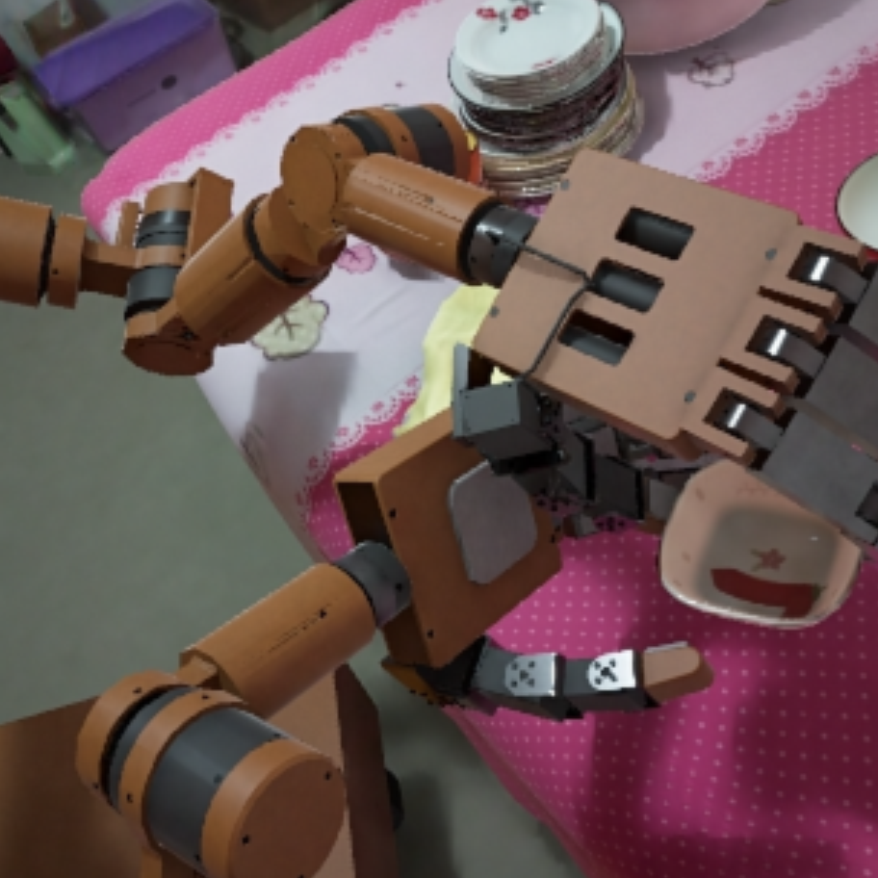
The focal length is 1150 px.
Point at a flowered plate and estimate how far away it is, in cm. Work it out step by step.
Position in the image: (529, 21)
Endpoints: (456, 54), (597, 7)
Span in the image = sqrt((597 - 456)^2 + (54 - 7)^2) = 149 px
Real span ≈ 13.7 cm
Depth = focal length * real span / span in the image = 1150 * 13.7 / 149 = 105.7 cm
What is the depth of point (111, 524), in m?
1.85
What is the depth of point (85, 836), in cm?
112.3
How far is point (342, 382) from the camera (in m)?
1.08
